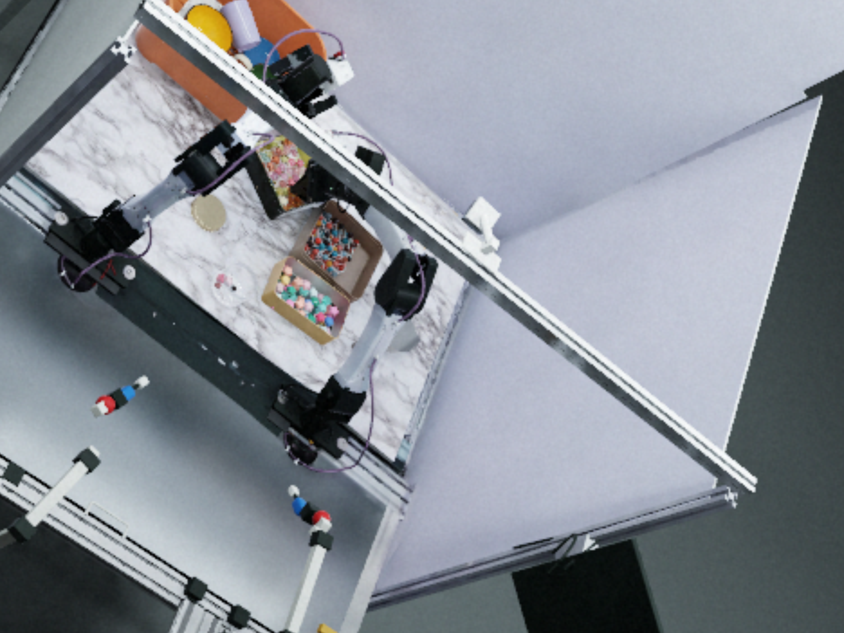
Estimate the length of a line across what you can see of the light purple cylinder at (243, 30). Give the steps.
Actual size: about 11.0 cm
Opposite edges: (231, 1), (251, 48)
Size in the image = sqrt((251 - 231)^2 + (48 - 1)^2) = 51 px
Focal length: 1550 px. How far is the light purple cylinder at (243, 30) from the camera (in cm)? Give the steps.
Distance from the camera = focal length * actual size / size in the image = 1550 * 11.0 / 51 = 334.3 cm
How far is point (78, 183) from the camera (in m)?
3.166
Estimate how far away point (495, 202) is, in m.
3.841
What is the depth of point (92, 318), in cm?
308.6
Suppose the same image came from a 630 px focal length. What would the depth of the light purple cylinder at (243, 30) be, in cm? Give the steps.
Distance from the camera = focal length * actual size / size in the image = 630 * 11.0 / 51 = 135.9 cm
